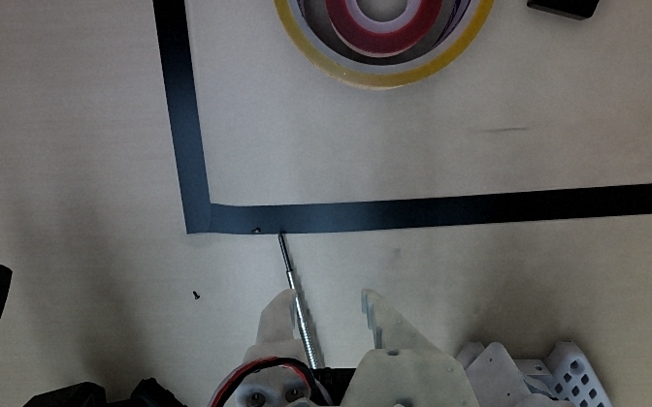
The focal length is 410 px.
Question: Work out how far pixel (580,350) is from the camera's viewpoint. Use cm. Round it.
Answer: 24 centimetres

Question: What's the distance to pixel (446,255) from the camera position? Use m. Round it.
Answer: 0.24 metres

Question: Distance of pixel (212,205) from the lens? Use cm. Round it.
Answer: 24 centimetres

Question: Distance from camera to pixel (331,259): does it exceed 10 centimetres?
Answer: yes

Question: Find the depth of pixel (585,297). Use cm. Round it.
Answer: 24 centimetres

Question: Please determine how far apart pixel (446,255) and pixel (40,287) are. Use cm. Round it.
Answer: 25 centimetres

